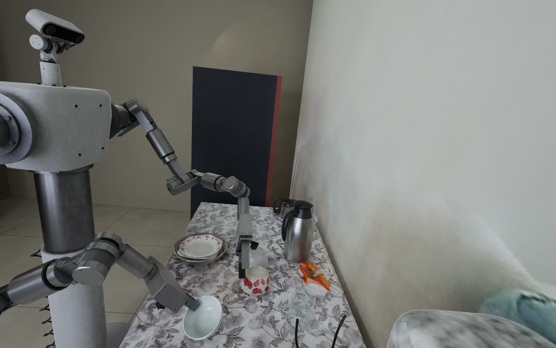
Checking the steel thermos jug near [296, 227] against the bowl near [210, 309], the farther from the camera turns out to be the steel thermos jug.
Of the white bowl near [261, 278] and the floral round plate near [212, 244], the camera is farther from the floral round plate.
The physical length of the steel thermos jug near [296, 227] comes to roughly 25 centimeters.
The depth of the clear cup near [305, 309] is 81 centimeters.
